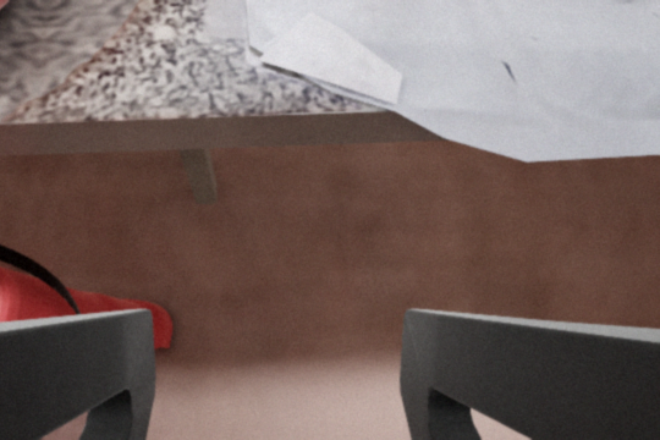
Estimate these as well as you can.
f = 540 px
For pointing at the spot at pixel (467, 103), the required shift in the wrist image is up.
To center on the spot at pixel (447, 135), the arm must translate right.
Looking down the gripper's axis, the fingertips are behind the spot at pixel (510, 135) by 18.2 cm.
